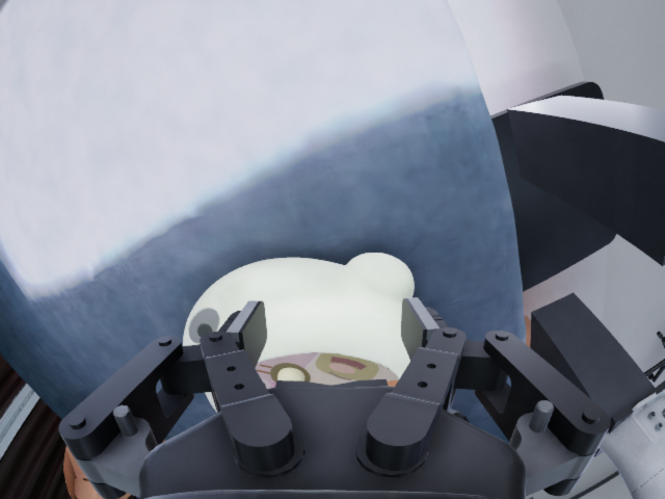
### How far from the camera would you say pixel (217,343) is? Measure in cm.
10.1

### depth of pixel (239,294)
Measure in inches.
7.5

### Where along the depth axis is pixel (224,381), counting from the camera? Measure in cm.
7.2

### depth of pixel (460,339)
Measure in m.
0.099

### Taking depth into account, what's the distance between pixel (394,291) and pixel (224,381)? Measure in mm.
137

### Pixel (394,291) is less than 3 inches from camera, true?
No.

